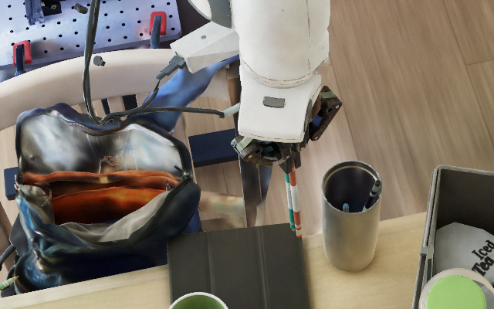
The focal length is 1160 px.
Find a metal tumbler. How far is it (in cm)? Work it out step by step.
Position in the image: (341, 234)
Edges: (322, 215), (379, 215)
Apparent size = 379 - 322 = 57 px
Physical size ≈ 7.5 cm
Depth = focal length × physical size / apparent size = 1160 × 7.5 / 57 = 152.6 cm
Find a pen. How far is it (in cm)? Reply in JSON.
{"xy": [373, 191], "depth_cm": 150.3}
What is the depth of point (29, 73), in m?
1.714
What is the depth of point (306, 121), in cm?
112.1
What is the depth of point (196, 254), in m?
1.656
